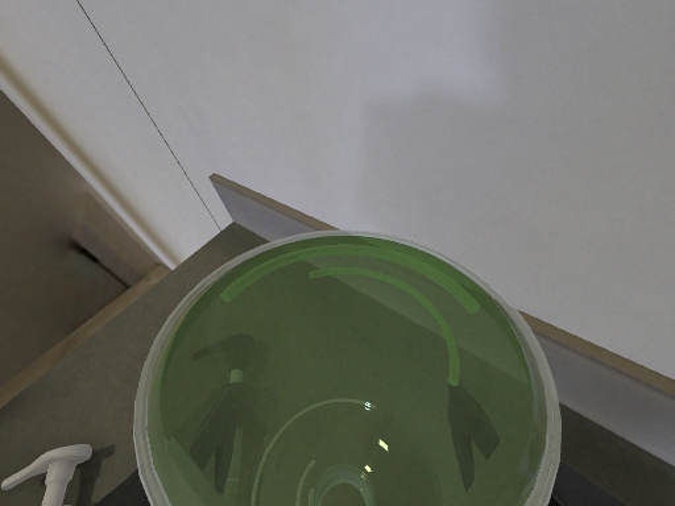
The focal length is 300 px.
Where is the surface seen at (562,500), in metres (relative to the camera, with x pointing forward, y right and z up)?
(0.052, 0.039, -0.043)

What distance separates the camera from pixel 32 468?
166 millimetres

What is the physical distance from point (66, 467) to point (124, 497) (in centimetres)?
17.7

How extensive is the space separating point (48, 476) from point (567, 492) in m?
0.242

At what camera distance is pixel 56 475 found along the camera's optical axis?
0.163 meters

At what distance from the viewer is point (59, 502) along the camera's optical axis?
0.159 metres

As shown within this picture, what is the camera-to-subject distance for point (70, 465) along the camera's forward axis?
0.554 feet

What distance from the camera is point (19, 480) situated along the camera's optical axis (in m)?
0.167

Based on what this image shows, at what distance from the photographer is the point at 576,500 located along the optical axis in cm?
5.2

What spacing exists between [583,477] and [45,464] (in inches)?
9.78

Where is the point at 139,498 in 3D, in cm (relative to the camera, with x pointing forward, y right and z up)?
(5.4, -3.6, -4.5)

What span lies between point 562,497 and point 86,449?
0.235 metres

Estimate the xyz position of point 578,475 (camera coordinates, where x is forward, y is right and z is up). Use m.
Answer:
(0.057, 0.046, -0.043)

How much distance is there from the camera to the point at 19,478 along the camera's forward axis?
0.167m

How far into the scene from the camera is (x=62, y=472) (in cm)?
16.5

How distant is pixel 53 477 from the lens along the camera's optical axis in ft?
0.533
